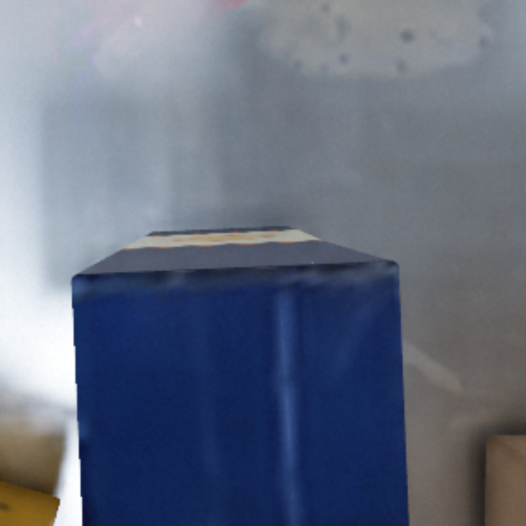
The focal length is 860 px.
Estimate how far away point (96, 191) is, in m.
0.274
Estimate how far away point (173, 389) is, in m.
0.114
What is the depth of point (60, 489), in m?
0.276
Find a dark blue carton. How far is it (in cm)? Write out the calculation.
Position in the image: (269, 430)
Edge pixels: (78, 454), (405, 441)
Size in the image = sqrt((405 - 78)**2 + (454 - 441)**2) = 327 px
Real size ~ 4.3 cm
Distance from the camera = focal length * real size / size in the image = 860 * 4.3 / 327 = 11.3 cm
